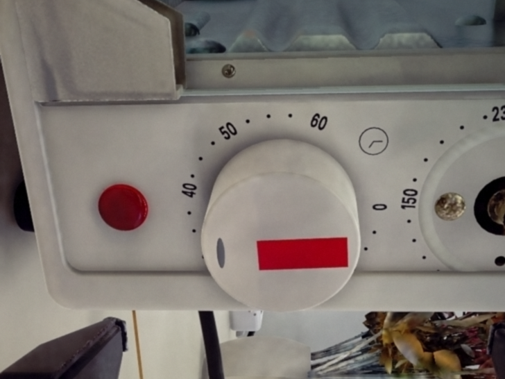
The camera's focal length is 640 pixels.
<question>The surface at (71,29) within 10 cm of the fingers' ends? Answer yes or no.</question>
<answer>Yes</answer>
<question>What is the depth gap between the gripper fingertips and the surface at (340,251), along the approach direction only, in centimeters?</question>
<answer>About 3.4 cm along the axis.</answer>
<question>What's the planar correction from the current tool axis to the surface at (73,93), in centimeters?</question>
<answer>It's 4.9 cm left and 2.9 cm up.</answer>
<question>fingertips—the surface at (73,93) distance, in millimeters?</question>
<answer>Close to 78 mm.</answer>
